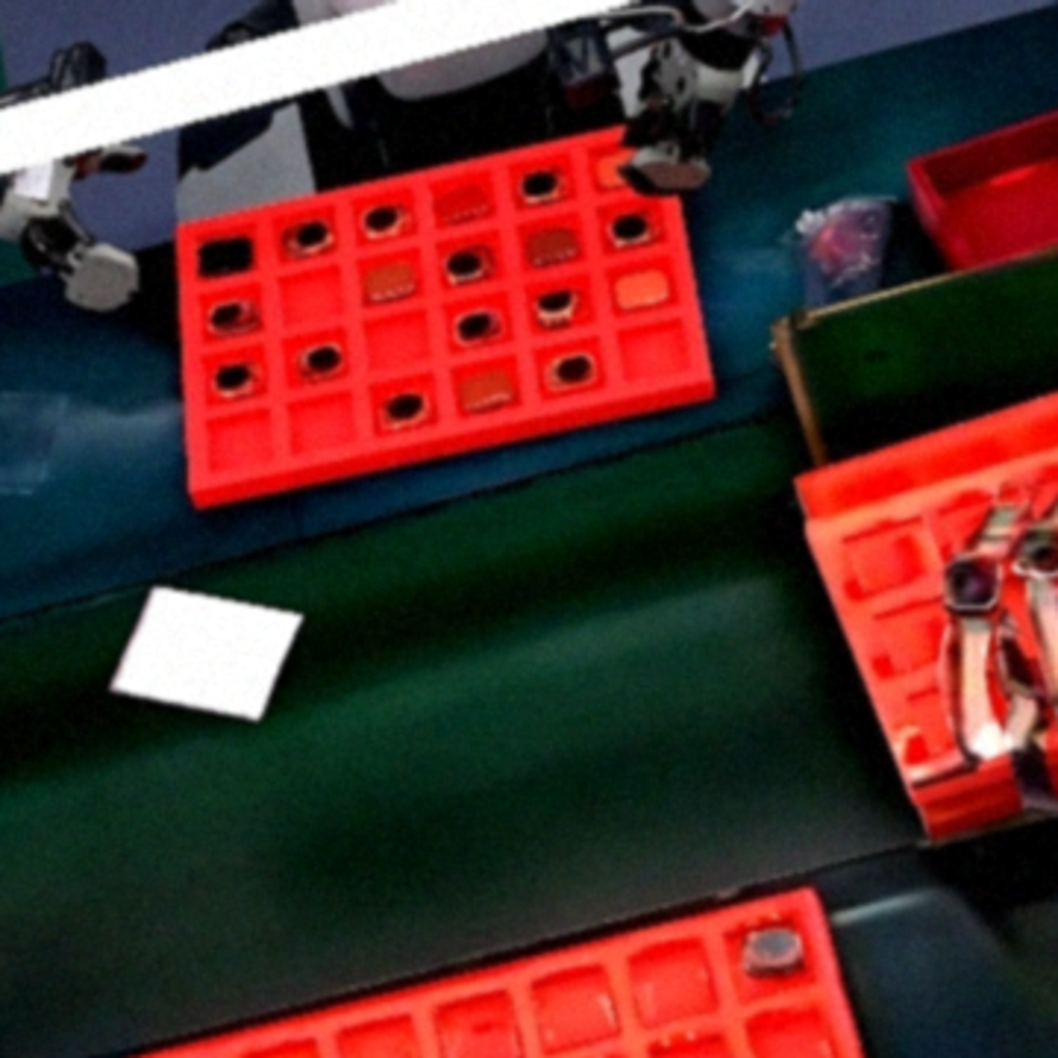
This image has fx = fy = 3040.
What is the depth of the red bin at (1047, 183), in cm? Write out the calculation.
Actual size ~ 9.4 cm
Opposite edges: (1016, 127), (1055, 243)
Size in the image = sqrt((1055 - 1016)**2 + (243 - 127)**2) = 122 px
Distance from the camera = focal length * actual size / size in the image = 3040 * 9.4 / 122 = 234.2 cm
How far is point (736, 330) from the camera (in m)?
2.314
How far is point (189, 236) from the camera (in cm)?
244.7
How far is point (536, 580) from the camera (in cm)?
222.6
